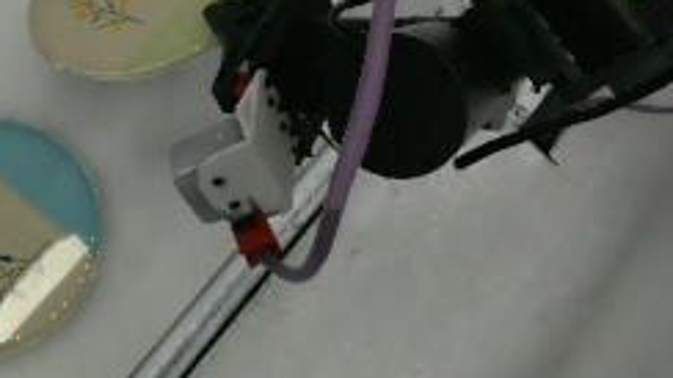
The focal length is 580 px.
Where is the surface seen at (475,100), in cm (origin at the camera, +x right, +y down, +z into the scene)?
(5.0, -3.4, 22.2)

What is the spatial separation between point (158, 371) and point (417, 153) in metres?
0.402

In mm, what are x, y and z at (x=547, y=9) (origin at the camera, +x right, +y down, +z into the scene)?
(89, -79, 262)

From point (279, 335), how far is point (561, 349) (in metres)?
0.255

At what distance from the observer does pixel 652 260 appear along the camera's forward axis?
1.993 feet

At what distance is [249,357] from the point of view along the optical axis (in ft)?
1.721

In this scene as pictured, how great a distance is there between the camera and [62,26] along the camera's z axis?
0.412 meters

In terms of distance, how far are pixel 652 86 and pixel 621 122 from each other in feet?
1.255

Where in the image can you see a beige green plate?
[117, 12]

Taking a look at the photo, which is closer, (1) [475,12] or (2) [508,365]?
(1) [475,12]

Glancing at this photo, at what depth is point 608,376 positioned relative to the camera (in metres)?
0.589

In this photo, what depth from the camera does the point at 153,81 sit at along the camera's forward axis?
53.0 centimetres

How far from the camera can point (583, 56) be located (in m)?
0.262

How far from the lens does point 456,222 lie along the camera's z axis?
1.880ft

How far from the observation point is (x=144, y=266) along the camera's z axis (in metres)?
0.516

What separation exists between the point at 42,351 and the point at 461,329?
375mm

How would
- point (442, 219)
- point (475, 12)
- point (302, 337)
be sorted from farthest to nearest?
point (442, 219), point (302, 337), point (475, 12)

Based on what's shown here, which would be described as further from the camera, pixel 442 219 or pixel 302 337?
pixel 442 219
